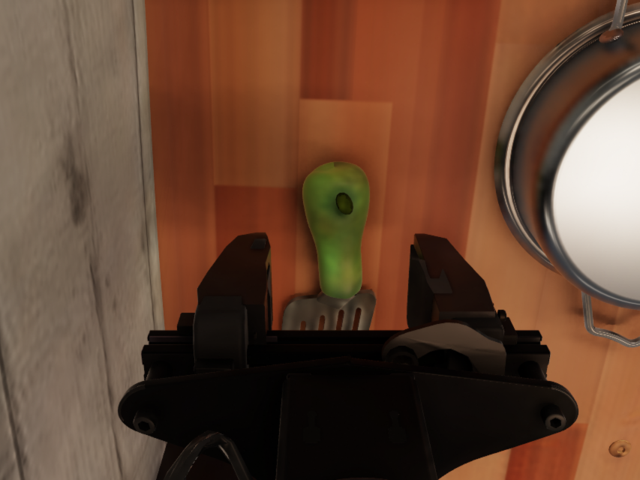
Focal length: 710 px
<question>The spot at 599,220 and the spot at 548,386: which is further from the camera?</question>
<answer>The spot at 599,220</answer>
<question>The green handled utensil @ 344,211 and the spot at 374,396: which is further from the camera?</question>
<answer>The green handled utensil @ 344,211</answer>
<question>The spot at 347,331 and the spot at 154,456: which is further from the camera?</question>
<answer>The spot at 154,456</answer>
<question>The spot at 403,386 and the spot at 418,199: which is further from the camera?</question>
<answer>The spot at 418,199</answer>
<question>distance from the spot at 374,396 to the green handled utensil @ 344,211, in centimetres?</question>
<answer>8.3cm</answer>
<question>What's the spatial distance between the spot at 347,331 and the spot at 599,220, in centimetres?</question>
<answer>8.7cm</answer>
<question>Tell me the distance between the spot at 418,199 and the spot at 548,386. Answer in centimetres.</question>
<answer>9.9cm</answer>
